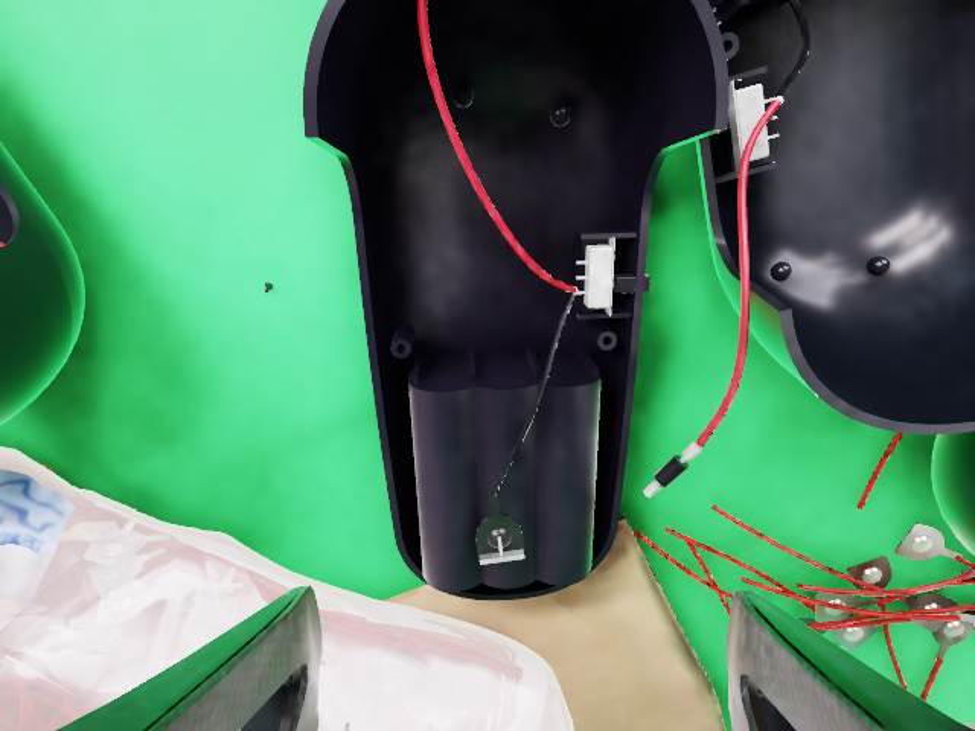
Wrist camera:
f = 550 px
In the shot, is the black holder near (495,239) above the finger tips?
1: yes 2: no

1

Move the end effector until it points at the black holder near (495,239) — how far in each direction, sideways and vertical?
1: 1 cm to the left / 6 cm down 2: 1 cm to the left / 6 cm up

2

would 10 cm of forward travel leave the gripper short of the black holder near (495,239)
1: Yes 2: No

2

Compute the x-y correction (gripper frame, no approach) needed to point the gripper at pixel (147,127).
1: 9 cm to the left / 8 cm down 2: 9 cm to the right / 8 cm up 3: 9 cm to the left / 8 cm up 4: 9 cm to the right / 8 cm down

3

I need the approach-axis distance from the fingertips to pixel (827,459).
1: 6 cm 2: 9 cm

1

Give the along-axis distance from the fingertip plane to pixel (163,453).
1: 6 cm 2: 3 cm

1

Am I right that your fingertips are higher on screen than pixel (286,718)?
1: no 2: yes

2

